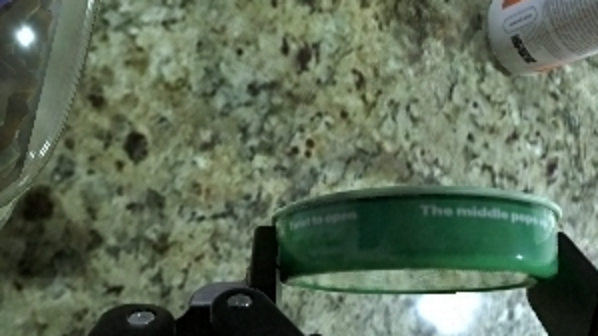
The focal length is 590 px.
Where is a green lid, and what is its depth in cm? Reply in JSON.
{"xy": [407, 243], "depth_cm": 12.1}
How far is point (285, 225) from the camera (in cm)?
14.2
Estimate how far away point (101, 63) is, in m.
0.221
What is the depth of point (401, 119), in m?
0.293
